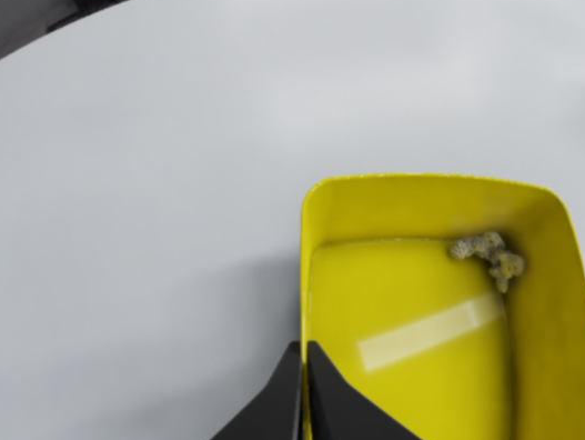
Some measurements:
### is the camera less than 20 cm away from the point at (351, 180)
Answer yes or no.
Yes

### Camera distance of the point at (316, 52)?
23.7 cm

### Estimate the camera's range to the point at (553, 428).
10.3 cm

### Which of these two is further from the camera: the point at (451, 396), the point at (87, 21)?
The point at (87, 21)

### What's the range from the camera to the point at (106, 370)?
15.1 cm

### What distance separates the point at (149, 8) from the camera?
27.3 cm

